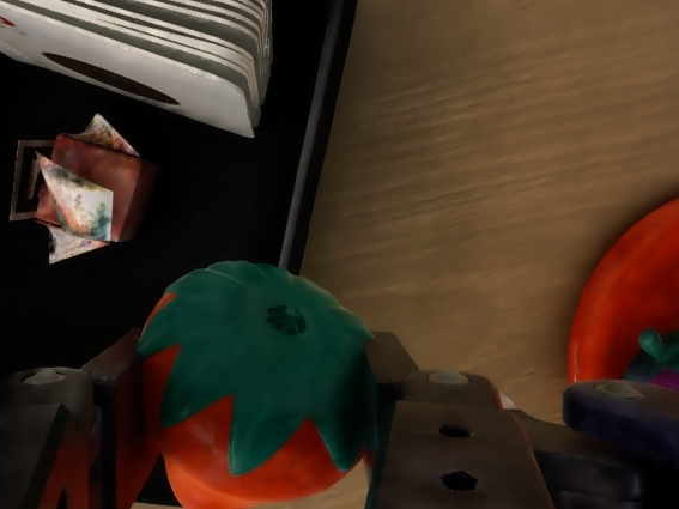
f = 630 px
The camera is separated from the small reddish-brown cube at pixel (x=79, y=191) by 0.187 m.
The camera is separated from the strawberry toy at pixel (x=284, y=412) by 0.094 m.
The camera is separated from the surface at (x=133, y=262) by 0.228 m.
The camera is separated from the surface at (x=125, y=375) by 0.090 m.
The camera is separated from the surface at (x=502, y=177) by 0.249 m.
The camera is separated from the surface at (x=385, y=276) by 0.247 m.
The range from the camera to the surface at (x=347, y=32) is 0.172 m.
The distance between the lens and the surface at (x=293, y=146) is 0.233 m.
